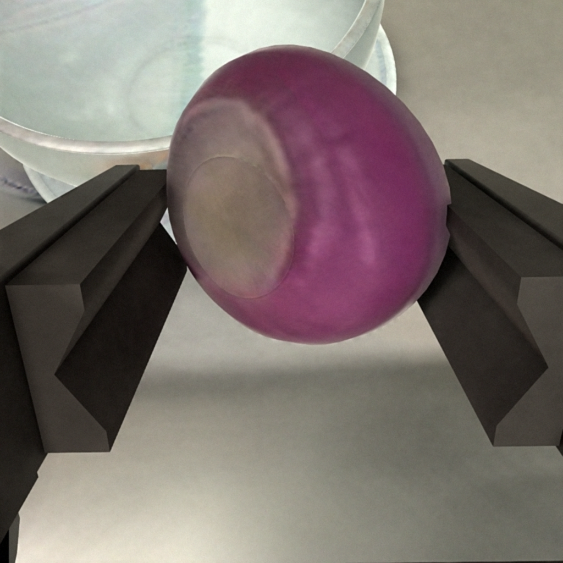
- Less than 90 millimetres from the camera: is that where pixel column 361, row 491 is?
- No
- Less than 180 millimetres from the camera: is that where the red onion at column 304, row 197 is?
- Yes
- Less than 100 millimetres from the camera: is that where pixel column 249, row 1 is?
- No
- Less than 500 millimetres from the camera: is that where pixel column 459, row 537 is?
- Yes
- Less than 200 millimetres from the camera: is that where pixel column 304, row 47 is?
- Yes
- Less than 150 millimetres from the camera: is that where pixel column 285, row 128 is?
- Yes
